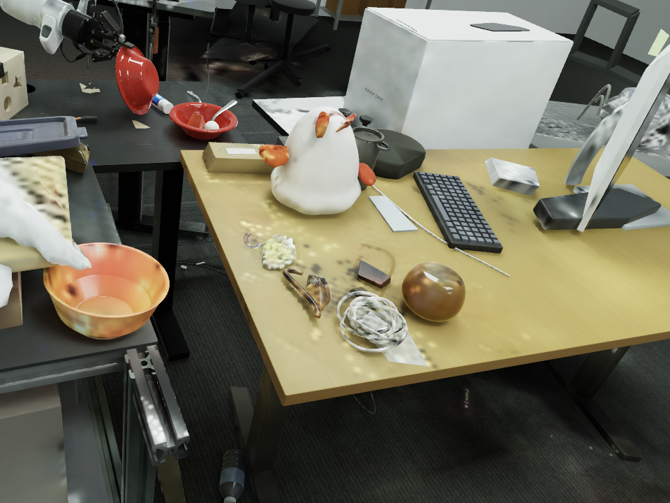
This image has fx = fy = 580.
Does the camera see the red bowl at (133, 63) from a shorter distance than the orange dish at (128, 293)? no
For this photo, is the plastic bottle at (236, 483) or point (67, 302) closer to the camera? point (67, 302)
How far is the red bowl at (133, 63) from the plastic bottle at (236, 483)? 1.10 m
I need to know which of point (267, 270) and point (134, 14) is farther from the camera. point (134, 14)
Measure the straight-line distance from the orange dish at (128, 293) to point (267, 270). 0.29 m
